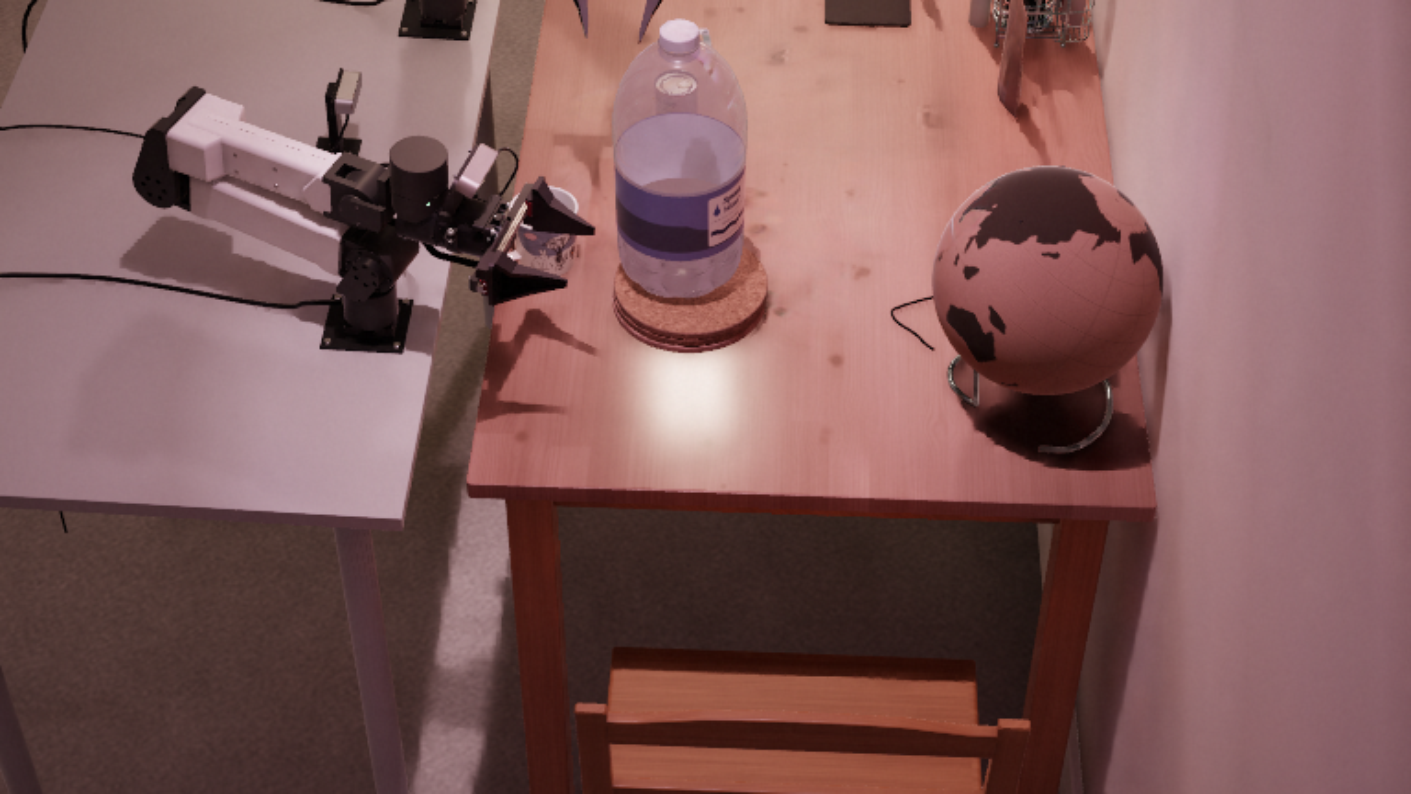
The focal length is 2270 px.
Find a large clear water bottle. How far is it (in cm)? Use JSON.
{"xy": [688, 186], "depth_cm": 248.7}
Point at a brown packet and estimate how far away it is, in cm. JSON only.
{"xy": [1016, 10], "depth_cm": 287.6}
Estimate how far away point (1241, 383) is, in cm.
204.8
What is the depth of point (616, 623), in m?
3.285
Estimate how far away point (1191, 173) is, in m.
2.328
